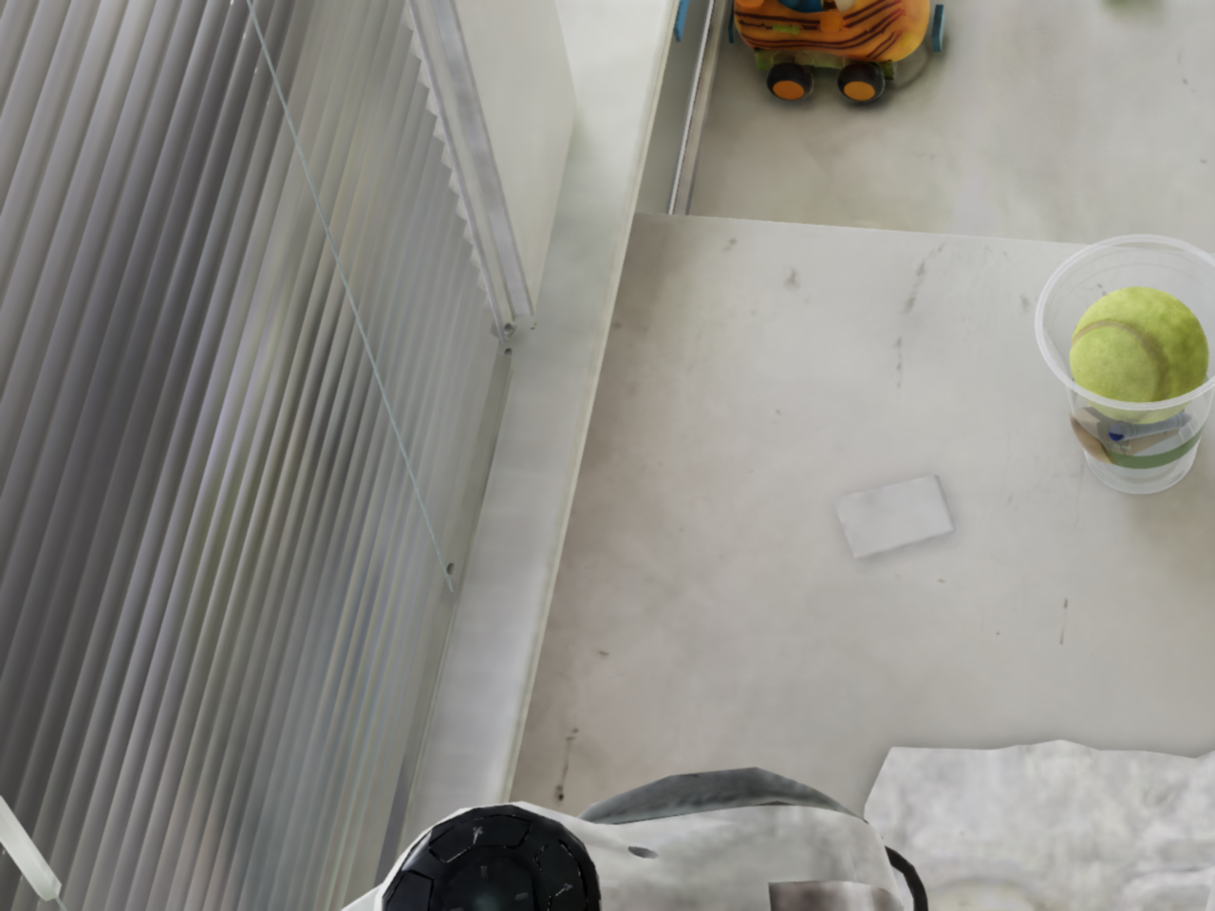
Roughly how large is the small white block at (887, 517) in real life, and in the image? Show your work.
True span ≈ 5.1 cm
Edge pixels: (843, 530), (947, 500)
Span in pixels = √((947 - 843)² + (530 - 500)²) = 108 px
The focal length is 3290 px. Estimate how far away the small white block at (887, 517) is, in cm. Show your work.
Depth = focal length · true span / span in pixels = 3290 · 5.1 / 108 = 155.4 cm
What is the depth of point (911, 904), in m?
1.46
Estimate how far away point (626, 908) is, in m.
1.02
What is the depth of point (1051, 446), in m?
1.58
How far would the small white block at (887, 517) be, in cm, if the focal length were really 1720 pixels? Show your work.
Depth = focal length · true span / span in pixels = 1720 · 5.1 / 108 = 81.2 cm
